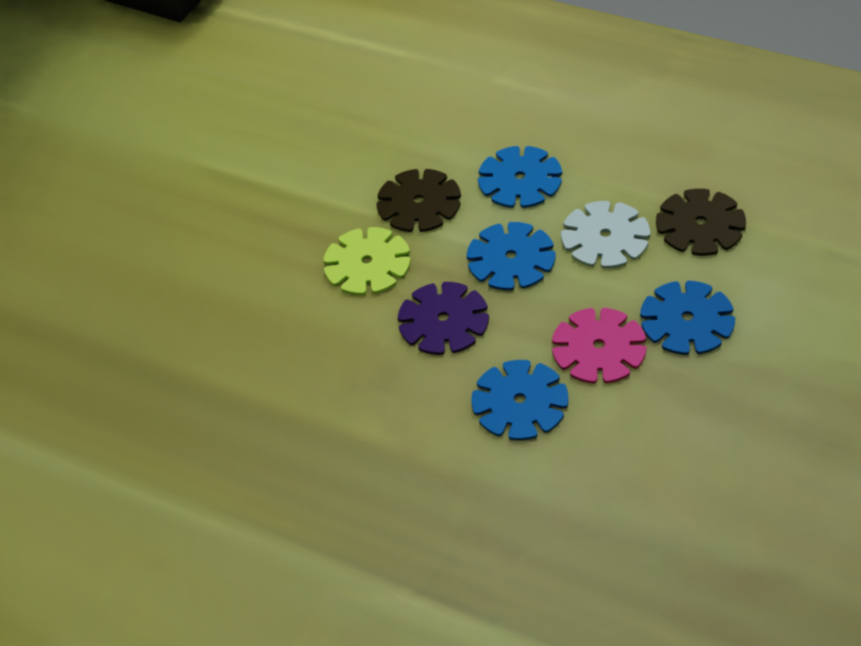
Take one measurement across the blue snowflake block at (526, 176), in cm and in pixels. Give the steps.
Real size: about 2.8 cm
Endpoints: (480, 176), (552, 176)
Apparent size = 552 - 480 = 72 px
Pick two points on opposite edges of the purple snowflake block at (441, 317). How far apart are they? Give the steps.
Real size: about 2.7 cm
Endpoints: (412, 322), (486, 312)
Apparent size = sqrt((486 - 412)^2 + (322 - 312)^2) = 75 px
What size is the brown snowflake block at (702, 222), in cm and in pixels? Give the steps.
Real size: about 3.3 cm
Endpoints: (655, 222), (745, 222)
Apparent size = 745 - 655 = 90 px
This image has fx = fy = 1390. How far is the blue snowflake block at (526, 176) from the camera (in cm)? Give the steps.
Depth = focal length * real size / apparent size = 1390 * 2.8 / 72 = 54.1 cm
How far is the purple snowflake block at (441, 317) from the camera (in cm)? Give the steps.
Depth = focal length * real size / apparent size = 1390 * 2.7 / 75 = 50.0 cm
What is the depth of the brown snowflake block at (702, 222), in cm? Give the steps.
Depth = focal length * real size / apparent size = 1390 * 3.3 / 90 = 51.0 cm
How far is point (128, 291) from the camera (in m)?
0.53
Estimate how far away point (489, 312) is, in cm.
50.4
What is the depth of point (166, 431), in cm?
48.3
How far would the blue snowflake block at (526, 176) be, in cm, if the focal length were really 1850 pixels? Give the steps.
Depth = focal length * real size / apparent size = 1850 * 2.8 / 72 = 71.9 cm
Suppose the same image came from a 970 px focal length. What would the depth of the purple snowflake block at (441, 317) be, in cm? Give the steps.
Depth = focal length * real size / apparent size = 970 * 2.7 / 75 = 34.9 cm
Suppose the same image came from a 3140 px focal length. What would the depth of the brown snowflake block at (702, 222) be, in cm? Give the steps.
Depth = focal length * real size / apparent size = 3140 * 3.3 / 90 = 115.1 cm
